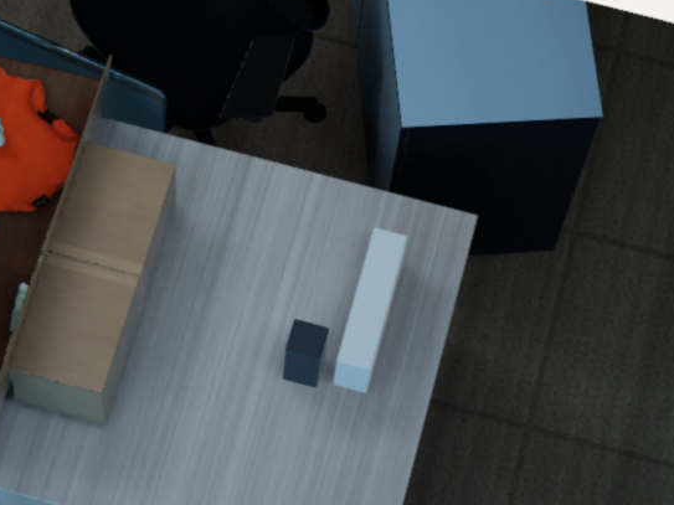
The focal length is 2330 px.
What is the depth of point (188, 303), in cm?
464.0
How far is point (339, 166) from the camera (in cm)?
550.0
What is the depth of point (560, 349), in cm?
532.9
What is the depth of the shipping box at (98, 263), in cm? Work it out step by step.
Real size ≈ 52.4 cm
Edges: (51, 410), (134, 154)
Size in the image = √((134 − 51)² + (410 − 154)²) = 269 px
Distance = focal length × real size ÷ size in the image = 2330 × 52.4 ÷ 269 = 453.9 cm
